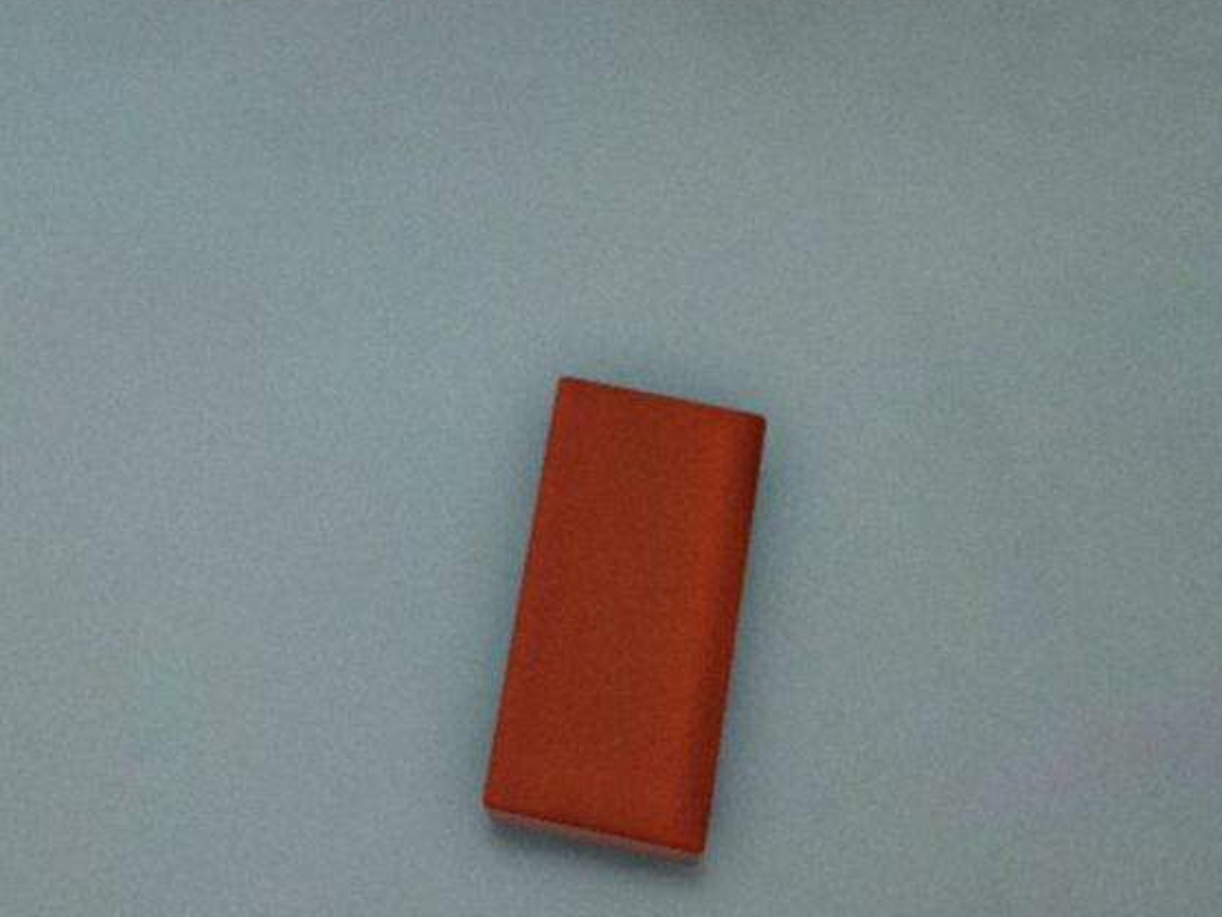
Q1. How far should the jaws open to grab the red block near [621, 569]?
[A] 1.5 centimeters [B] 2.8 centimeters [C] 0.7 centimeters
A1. B

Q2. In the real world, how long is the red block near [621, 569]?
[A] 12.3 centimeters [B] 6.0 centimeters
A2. B

